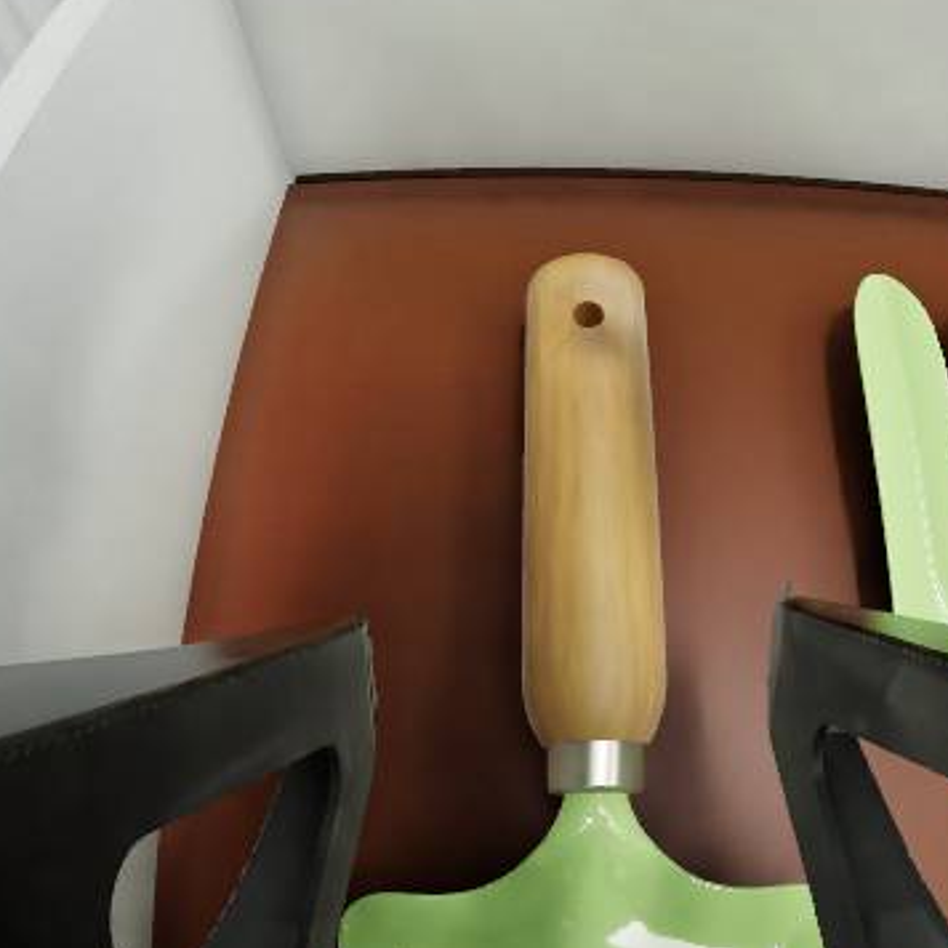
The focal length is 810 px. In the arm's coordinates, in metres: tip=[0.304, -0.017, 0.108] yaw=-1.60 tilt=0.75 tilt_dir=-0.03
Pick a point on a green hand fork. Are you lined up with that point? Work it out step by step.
Green hand fork: at (912, 376)
Where the gripper would land if lowered vertically: (572, 688)
Offset right in the image: about 0.064 m
Offset up in the image: about 0.056 m
Image right, in the arm's axes = (cos(yaw), sin(yaw)) = (cos(-1.60), sin(-1.60)) = (-0.029, -1.000)
Image up, in the arm's axes = (-sin(yaw), cos(yaw)) = (1.000, -0.029)
Move = offset right * image right + offset up * image up = 0.064 * (-0.029, -1.000) + 0.056 * (1.000, -0.029) = (0.054, -0.066) m
New position = tip + move = (0.304, -0.017) + (0.054, -0.066) = (0.358, -0.083) m
Distance to move = sqrt(0.054^2 + (-0.066)^2) = 0.085 m
Lined up (within 0.02 m)? 0.085 >= 0.02, so no
